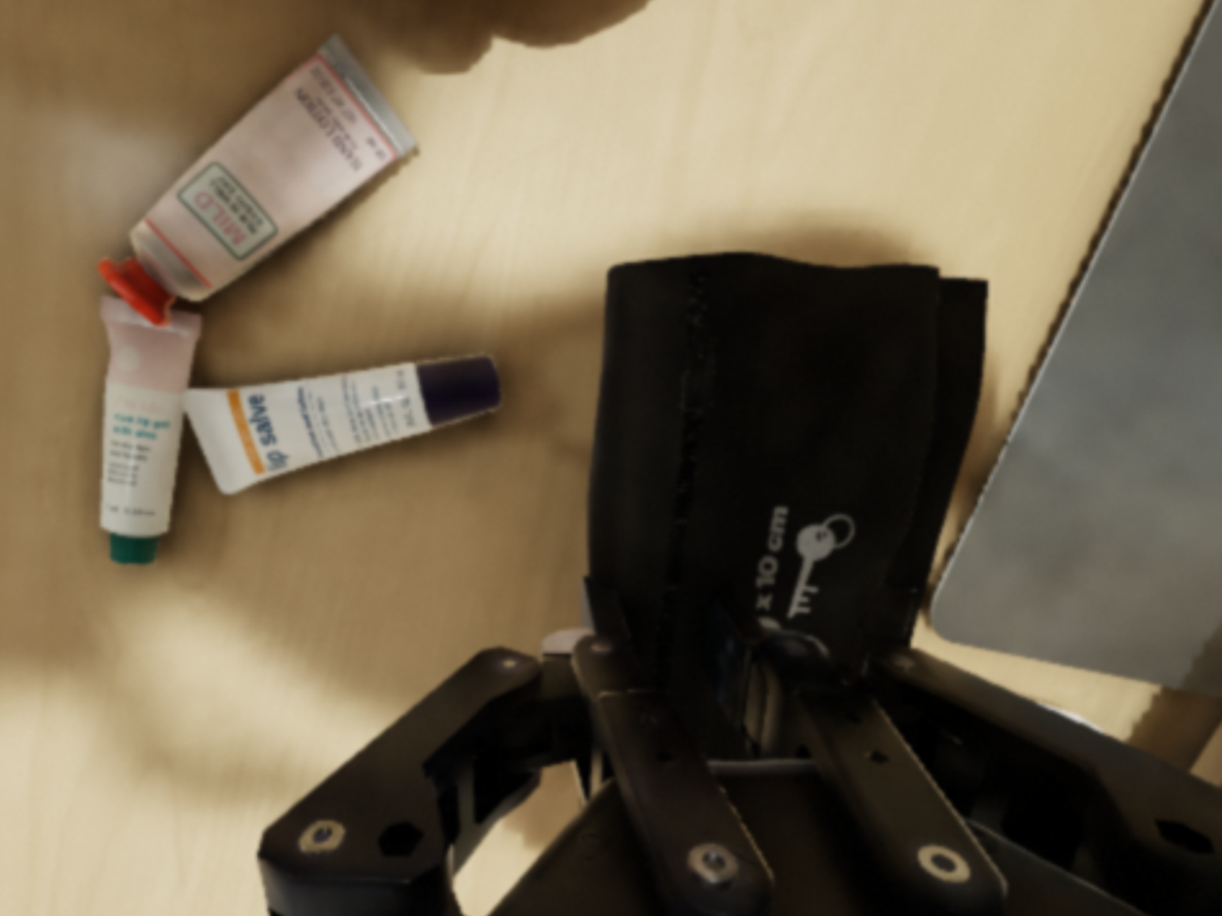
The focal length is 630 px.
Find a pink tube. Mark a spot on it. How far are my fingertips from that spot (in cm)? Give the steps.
Where the fingertips would meet: at (652, 610), depth: about 17.0 cm
Pink tube: at (217, 230), depth: about 15.2 cm
Forward = object depth - fingertip depth = 15.2 - 17.0 = -1.8 cm
Right of the fingertips: about -10.8 cm
Down from the fingertips: about -9.3 cm
Straight-line distance = sqrt(forward^2 + right^2 + down^2) = sqrt((-1.8)^2 + (-10.8)^2 + (-9.3)^2) = 14.4 cm
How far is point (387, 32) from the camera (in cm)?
15.8
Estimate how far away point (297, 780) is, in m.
0.219
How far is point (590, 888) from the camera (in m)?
0.074
